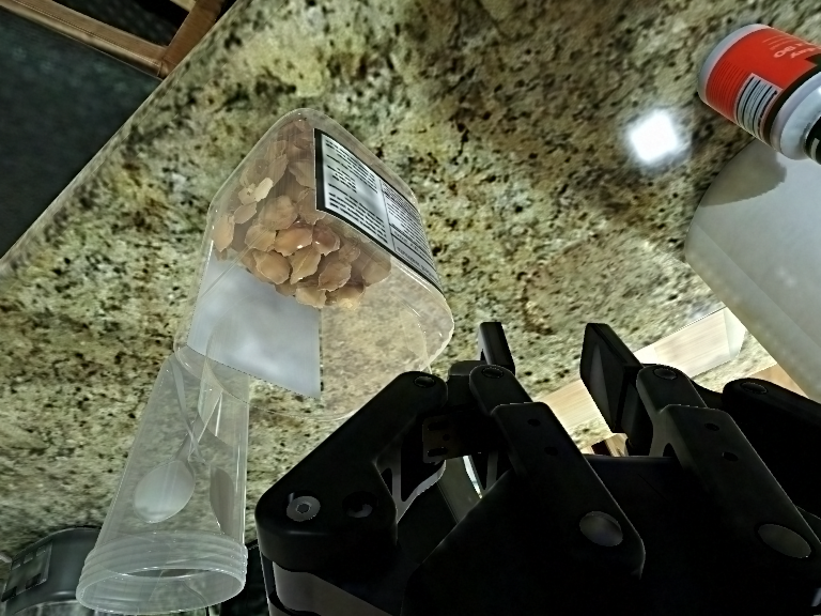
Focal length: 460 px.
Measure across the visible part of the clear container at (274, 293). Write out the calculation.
Physical size: about 16.6 cm
Edge pixels: (179, 363), (418, 204)
Size in pixels = sqrt((418 - 179)^2 + (363 - 204)^2) = 287 px
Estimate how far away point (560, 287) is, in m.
0.43
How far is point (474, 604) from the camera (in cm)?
6.3
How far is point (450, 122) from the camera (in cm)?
30.3
